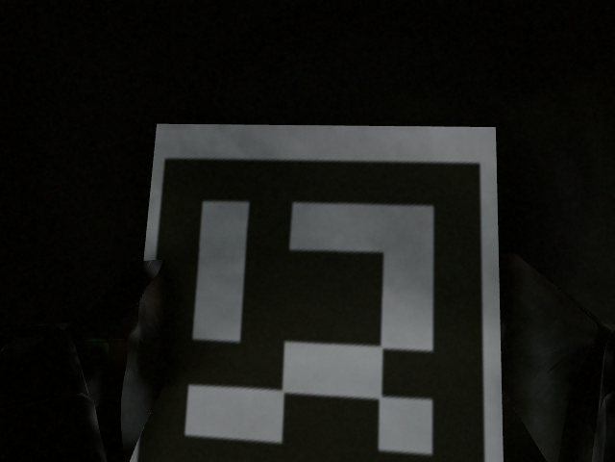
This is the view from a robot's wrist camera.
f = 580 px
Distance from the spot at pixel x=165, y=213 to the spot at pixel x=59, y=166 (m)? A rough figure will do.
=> They're about 0.03 meters apart.
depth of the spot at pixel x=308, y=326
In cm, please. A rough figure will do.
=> Roughly 10 centimeters.
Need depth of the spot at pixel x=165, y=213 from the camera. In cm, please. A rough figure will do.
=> 11 centimeters from the camera.
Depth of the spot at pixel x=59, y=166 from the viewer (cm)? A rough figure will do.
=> 12 centimeters or so.
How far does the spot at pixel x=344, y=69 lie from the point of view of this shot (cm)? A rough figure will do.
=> 14 centimeters, roughly.
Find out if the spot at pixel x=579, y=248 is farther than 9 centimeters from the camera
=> Yes
